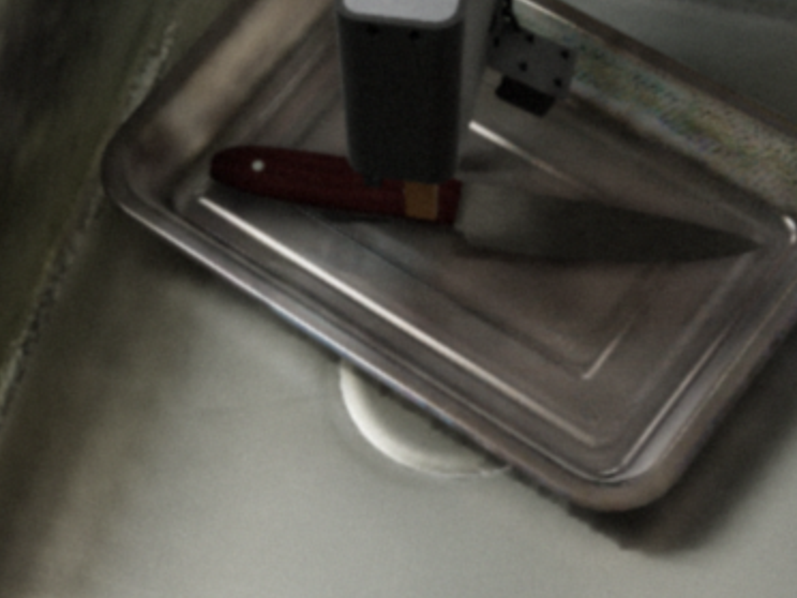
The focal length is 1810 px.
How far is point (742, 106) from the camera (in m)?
0.798
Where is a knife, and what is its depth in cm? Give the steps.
Location: (624, 228)
Endpoints: (210, 164), (717, 259)
Size in the image = √((717 - 210)² + (259 - 164)²) = 516 px
Physical size ≈ 23.3 cm
Distance from the camera = focal length × physical size / size in the image = 1810 × 23.3 / 516 = 81.7 cm
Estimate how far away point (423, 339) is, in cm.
81.4
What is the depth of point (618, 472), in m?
0.771
